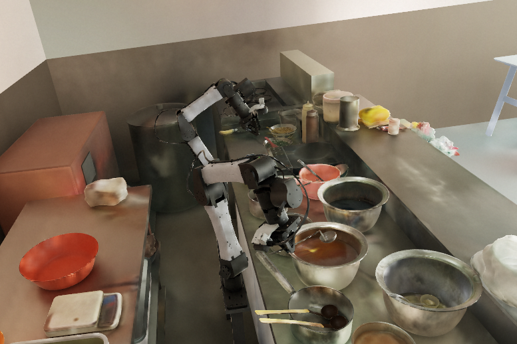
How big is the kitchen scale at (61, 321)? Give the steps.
Actual size ≈ 24.2 cm
Edges: (47, 317), (121, 307)
Size in pixels = sqrt((121 - 47)^2 + (317 - 307)^2) = 75 px
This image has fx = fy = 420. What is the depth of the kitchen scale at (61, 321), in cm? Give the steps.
Depth = focal length * actual size / size in pixels = 420 * 24.2 / 75 = 135.5 cm
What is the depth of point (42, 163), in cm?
226.7
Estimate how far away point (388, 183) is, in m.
1.688
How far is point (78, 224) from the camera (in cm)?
195.2
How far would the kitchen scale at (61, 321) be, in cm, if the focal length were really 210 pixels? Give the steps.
Depth = focal length * actual size / size in pixels = 210 * 24.2 / 75 = 67.8 cm
